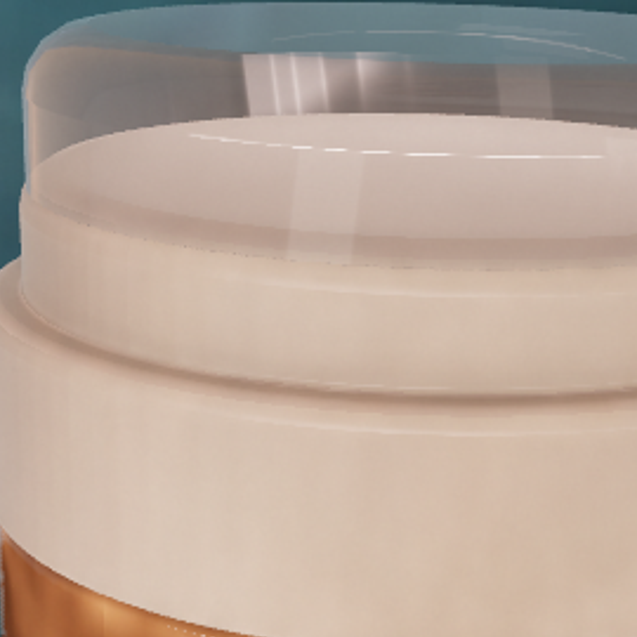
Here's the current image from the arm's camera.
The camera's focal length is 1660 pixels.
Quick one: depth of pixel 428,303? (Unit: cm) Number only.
10.3

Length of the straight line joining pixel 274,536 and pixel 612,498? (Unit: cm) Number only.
2.2

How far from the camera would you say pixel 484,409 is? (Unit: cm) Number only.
10.2

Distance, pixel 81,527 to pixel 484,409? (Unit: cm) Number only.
3.0

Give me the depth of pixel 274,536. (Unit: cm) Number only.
10.6

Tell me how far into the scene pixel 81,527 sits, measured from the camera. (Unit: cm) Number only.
11.4

